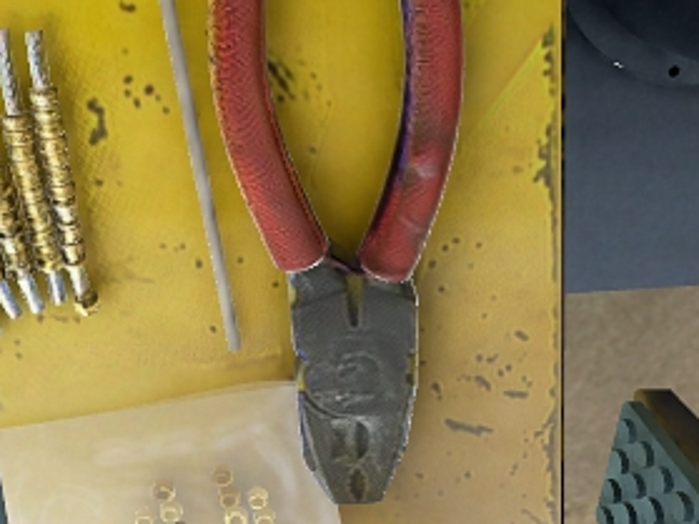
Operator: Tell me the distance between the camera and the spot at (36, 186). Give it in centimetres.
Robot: 15.4
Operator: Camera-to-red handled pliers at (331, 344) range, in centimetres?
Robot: 17.8
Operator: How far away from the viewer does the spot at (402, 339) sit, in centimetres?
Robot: 18.0
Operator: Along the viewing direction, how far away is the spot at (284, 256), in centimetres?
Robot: 16.2
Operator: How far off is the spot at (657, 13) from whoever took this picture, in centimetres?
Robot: 34.3
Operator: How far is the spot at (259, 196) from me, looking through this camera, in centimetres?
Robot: 15.4
